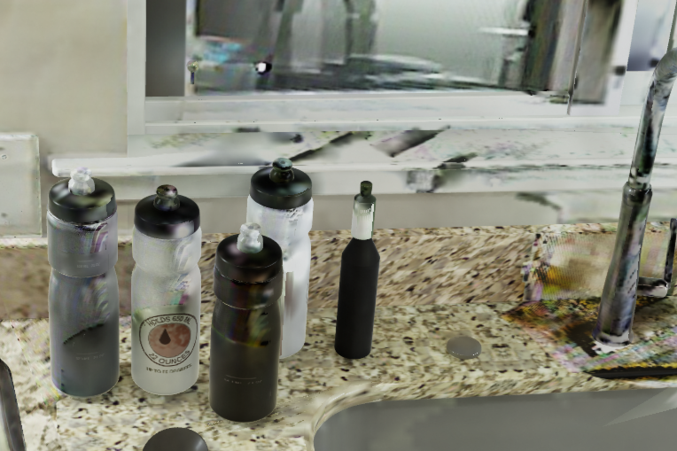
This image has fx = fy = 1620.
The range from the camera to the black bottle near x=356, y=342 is six feet.
